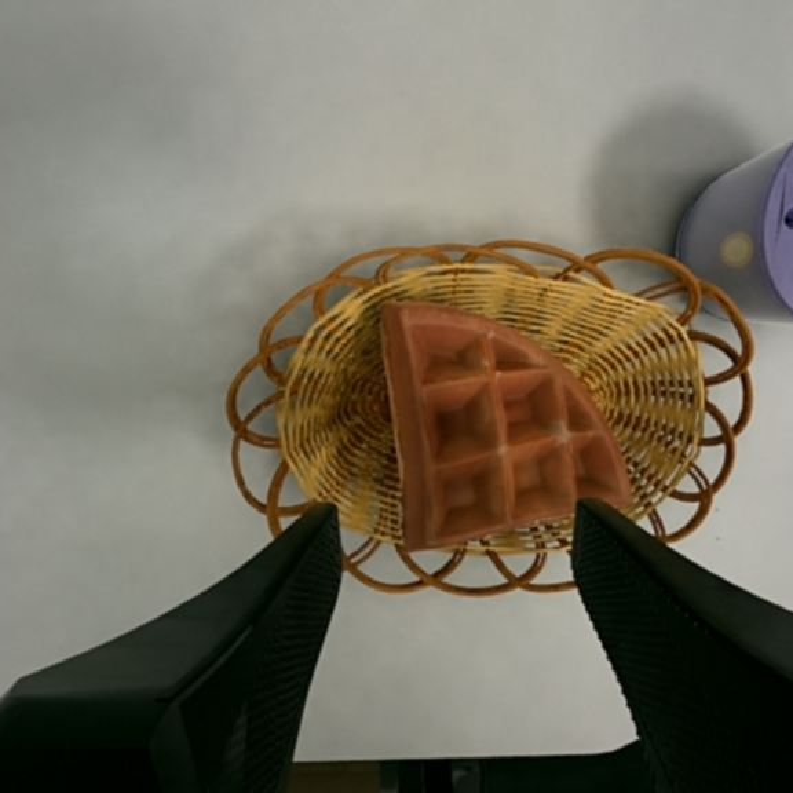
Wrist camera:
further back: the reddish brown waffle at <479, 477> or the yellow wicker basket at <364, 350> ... the yellow wicker basket
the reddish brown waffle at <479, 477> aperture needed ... 7.1 cm
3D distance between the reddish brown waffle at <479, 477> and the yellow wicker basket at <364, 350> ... 6.7 cm
